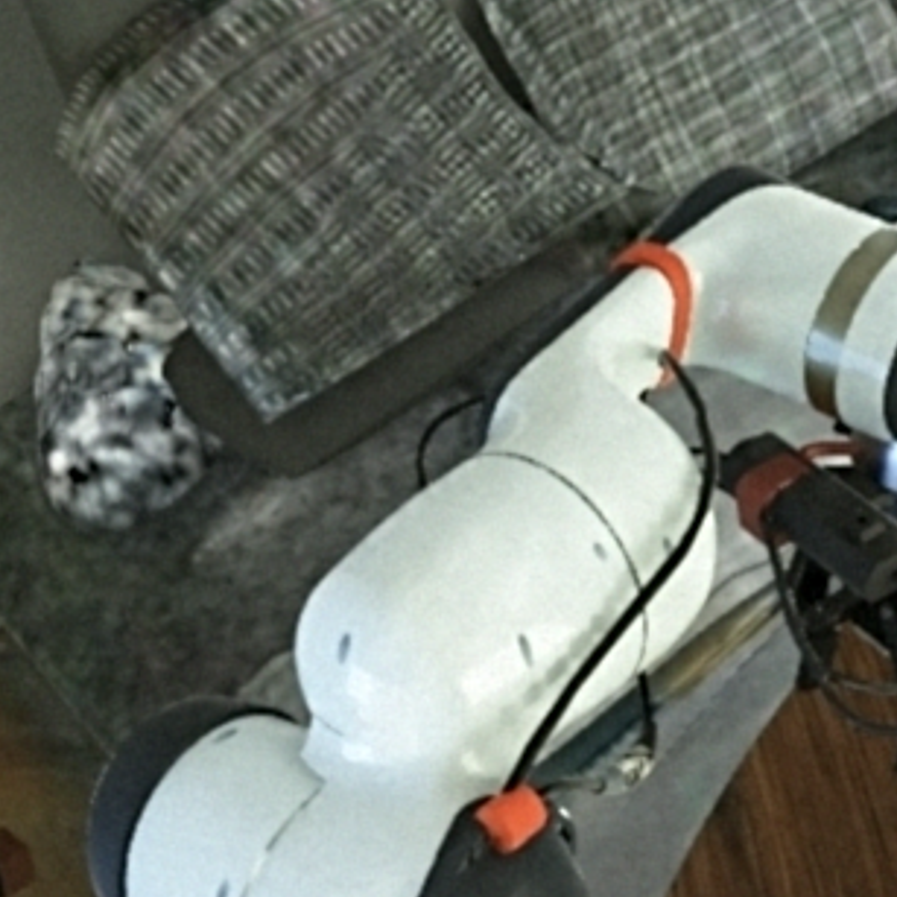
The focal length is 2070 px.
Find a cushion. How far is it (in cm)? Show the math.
Location: (366, 156)
Edges: (158, 280), (470, 39)
Size in pixels = sqrt((470 - 158)**2 + (280 - 39)**2) = 394 px
Physical size ~ 46.1 cm
Distance = focal length * physical size / size in pixels = 2070 * 46.1 / 394 = 242.2 cm
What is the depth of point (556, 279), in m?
2.453
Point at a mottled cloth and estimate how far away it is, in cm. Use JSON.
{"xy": [109, 439], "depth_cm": 240.7}
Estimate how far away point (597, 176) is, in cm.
244.7
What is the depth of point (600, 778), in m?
0.810
